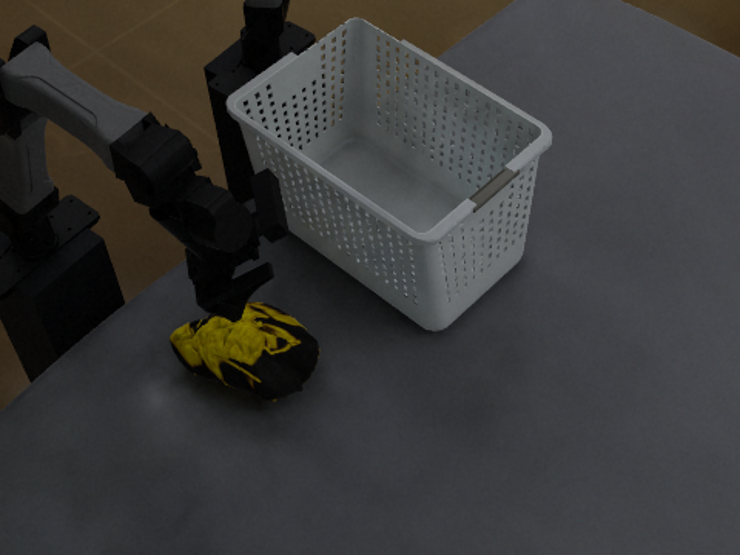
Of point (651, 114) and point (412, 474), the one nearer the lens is point (412, 474).
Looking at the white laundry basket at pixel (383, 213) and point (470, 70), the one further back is point (470, 70).
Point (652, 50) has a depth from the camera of 7 feet.
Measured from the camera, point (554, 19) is 7 feet away.
